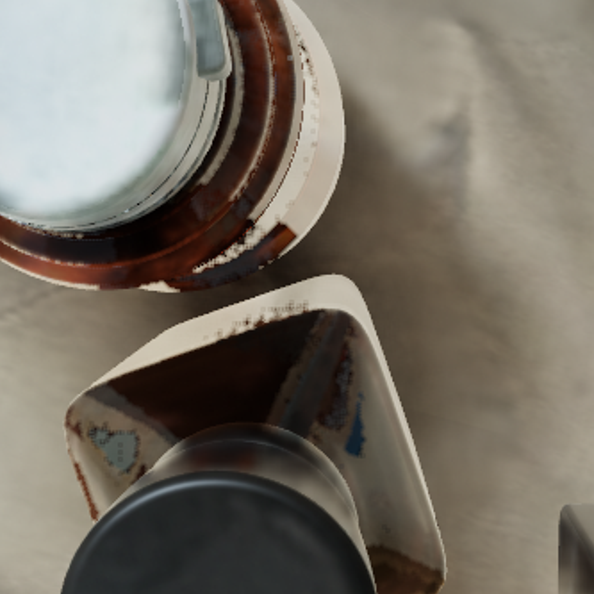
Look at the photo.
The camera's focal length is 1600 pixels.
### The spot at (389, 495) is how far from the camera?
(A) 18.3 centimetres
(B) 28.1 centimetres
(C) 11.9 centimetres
A

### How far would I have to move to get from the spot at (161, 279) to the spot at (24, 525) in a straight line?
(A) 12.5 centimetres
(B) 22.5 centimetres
A

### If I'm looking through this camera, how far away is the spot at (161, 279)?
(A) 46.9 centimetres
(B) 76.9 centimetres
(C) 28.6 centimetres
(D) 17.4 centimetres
D

